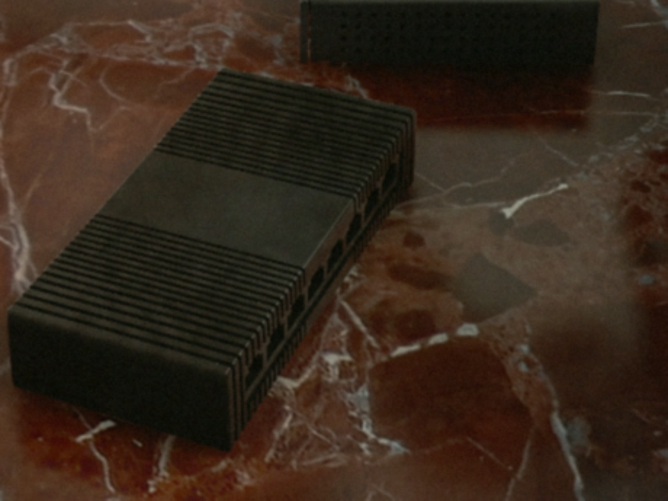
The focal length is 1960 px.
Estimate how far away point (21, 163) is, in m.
0.64
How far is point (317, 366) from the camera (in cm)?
54.7
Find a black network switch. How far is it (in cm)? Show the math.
Location: (189, 285)
Edges: (120, 184), (318, 318)
Apparent span = √((318 - 120)² + (318 - 184)²) = 239 px
Actual span ≈ 7.1 cm
Depth = focal length × actual span / apparent span = 1960 × 7.1 / 239 = 58.2 cm
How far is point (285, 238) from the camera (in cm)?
55.3
